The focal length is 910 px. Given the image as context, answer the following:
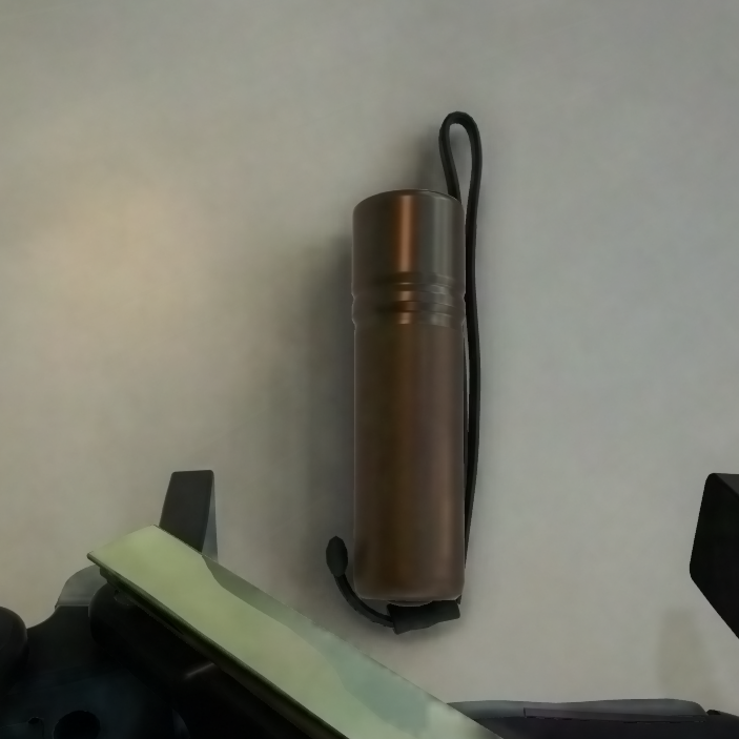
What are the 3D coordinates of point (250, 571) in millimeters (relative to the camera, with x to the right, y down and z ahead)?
(-28, 48, 214)

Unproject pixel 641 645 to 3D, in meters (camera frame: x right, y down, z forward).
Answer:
(0.065, 0.066, 0.218)

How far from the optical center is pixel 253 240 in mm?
231

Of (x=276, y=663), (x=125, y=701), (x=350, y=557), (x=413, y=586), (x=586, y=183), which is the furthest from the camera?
(x=586, y=183)

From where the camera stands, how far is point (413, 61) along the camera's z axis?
0.245m

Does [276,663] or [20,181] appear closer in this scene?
[276,663]

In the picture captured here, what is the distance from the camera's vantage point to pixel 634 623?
21.9cm

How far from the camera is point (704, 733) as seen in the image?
0.096 m

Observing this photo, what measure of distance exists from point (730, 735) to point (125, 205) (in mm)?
185

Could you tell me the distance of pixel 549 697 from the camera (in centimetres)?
21.4

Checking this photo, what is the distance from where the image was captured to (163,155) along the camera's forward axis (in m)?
0.234

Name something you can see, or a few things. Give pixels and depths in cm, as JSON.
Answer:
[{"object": "flashlight", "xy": [432, 468], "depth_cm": 19.7}]

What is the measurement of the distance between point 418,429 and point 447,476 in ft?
0.040

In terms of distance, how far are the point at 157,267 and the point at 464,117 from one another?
0.279 ft

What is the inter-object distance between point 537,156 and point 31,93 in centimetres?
13.1

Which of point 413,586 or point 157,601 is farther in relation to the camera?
point 413,586

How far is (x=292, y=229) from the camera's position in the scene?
23.3 centimetres

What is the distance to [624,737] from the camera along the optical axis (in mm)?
94
